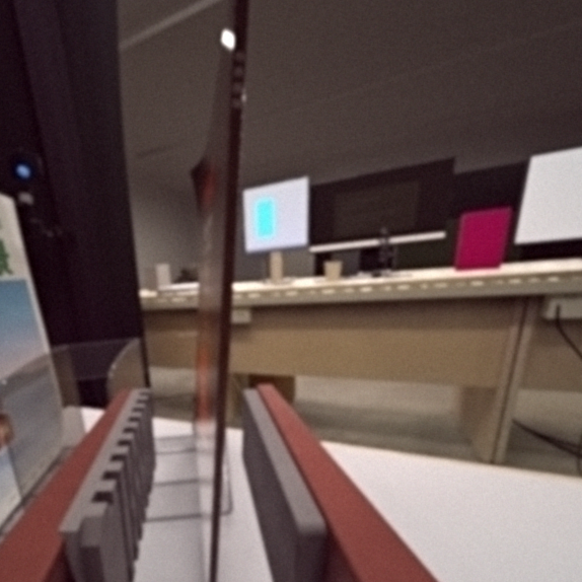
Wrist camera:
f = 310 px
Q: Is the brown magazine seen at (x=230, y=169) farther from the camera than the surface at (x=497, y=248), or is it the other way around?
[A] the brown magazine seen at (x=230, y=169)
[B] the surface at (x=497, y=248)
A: B
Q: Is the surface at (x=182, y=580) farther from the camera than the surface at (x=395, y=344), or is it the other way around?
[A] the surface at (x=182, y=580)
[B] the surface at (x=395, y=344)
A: B
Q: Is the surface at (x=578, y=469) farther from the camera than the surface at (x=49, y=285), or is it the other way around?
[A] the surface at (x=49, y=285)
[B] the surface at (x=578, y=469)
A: B
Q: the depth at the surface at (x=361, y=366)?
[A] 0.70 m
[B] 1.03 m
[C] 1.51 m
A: C
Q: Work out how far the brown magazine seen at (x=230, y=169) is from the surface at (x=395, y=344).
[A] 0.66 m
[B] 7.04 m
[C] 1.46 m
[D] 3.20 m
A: C
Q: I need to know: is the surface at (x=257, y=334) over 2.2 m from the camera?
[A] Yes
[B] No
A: B
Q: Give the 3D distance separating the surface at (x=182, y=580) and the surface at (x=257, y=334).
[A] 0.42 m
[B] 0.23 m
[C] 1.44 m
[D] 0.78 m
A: C
